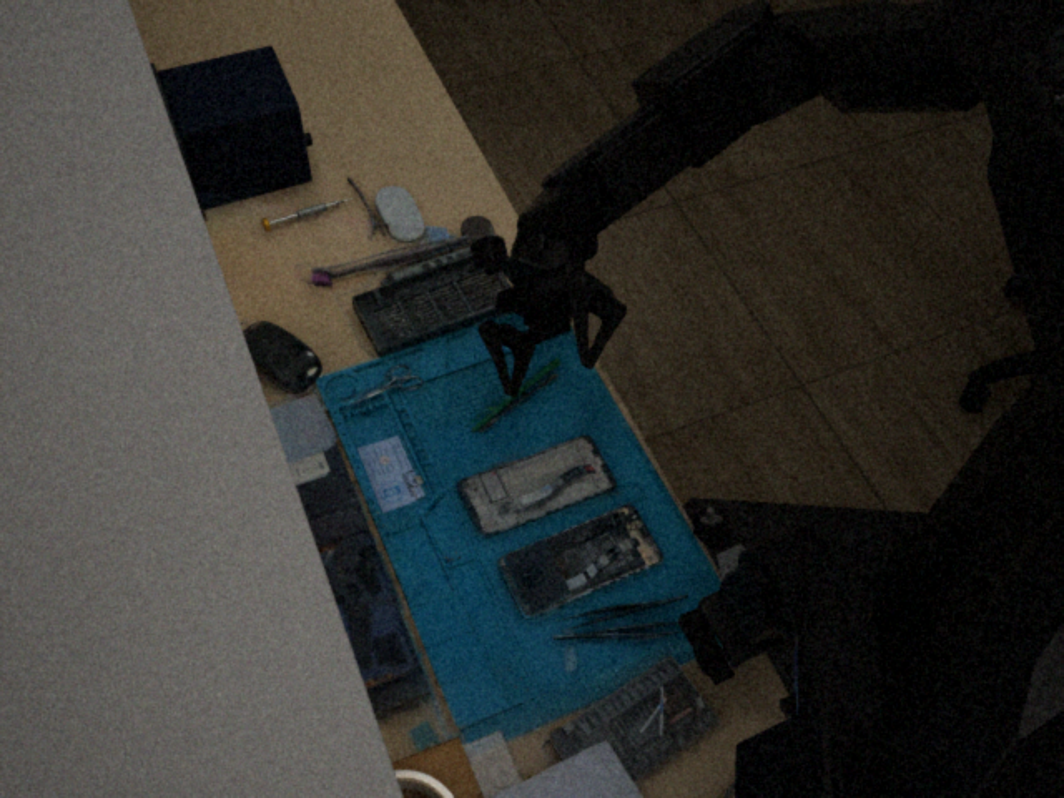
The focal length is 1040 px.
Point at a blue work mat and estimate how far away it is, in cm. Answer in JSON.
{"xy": [492, 704], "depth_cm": 97.6}
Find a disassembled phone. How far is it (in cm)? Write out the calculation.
Position in the image: (630, 552)
Edge pixels: (566, 528), (594, 593)
Span in pixels = sqrt((594 - 566)^2 + (593 - 528)^2) = 71 px
Actual span: about 7.6 cm
Depth = focal length * actual span / span in pixels = 1040 * 7.6 / 71 = 111.3 cm
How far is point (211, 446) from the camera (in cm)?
51.2
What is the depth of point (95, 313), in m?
0.555
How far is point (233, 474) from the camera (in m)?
0.504
